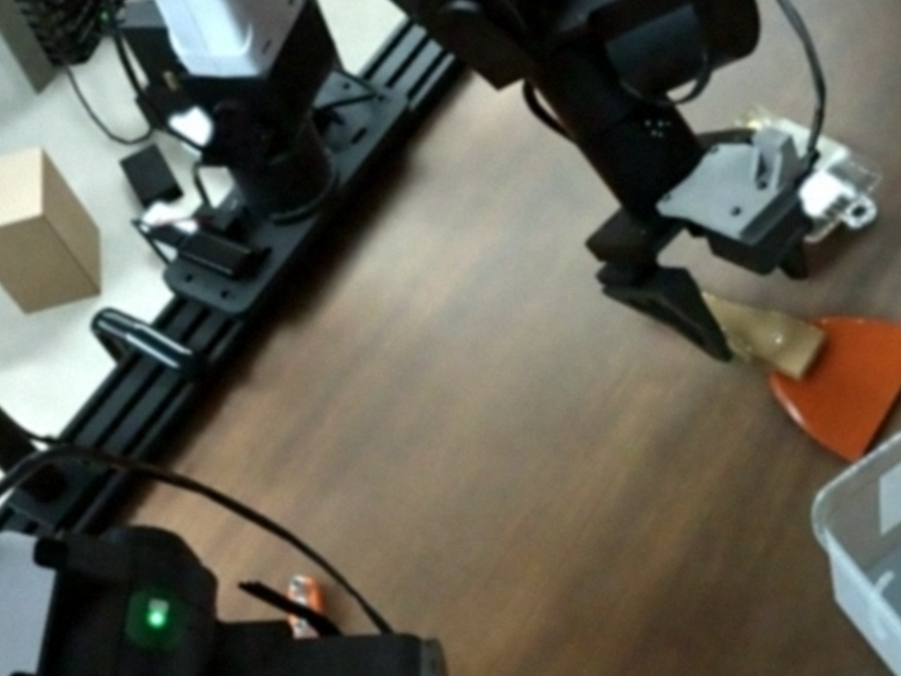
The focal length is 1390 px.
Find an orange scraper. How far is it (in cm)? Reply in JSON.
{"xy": [858, 360], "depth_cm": 82.4}
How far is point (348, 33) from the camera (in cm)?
213.1
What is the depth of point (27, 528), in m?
0.825
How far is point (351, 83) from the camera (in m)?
0.967
